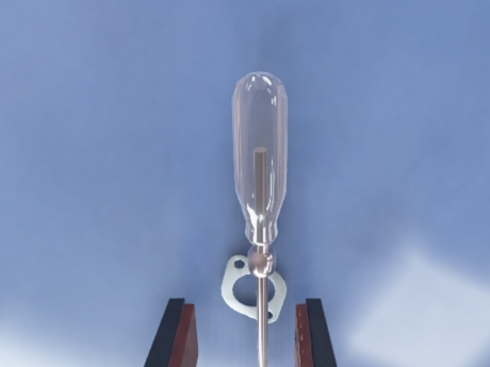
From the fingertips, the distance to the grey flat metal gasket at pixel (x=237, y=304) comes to 1.1cm.
